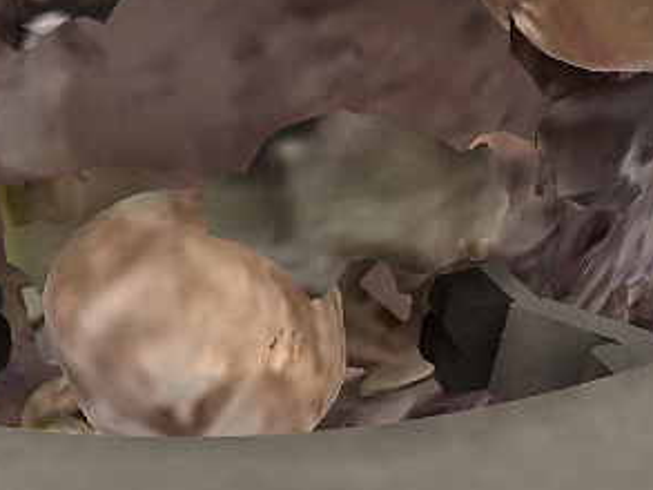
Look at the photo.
the surface at x=108, y=335 distance from lens: 6.1 centimeters
the surface at x=466, y=386 distance from the surface at x=542, y=477: 5.2 centimeters
depth reading for the surface at x=117, y=243: 6.4 centimeters
d(the surface at x=94, y=228, the surface at x=70, y=428): 5.1 centimeters
lens-to-surface at x=228, y=428 distance: 6.7 centimeters
further back: the surface at x=94, y=228 or the surface at x=466, y=386: The surface at x=466, y=386
sensor-to-surface at x=542, y=477 distance: 3.7 centimeters
